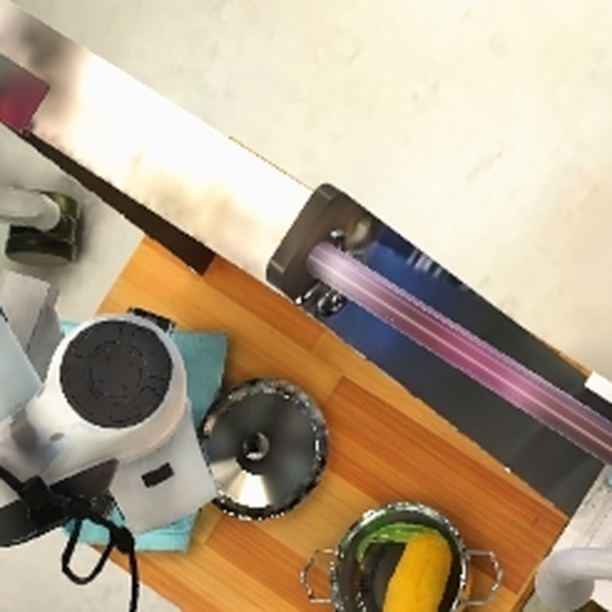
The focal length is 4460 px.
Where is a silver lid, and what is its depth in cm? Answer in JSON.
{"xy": [262, 439], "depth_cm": 304.8}
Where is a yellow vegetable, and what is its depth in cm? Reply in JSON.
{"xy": [414, 595], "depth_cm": 293.9}
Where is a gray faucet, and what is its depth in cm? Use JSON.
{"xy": [565, 590], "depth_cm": 277.0}
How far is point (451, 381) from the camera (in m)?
2.734
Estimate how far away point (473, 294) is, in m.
2.702
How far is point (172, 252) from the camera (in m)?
3.077
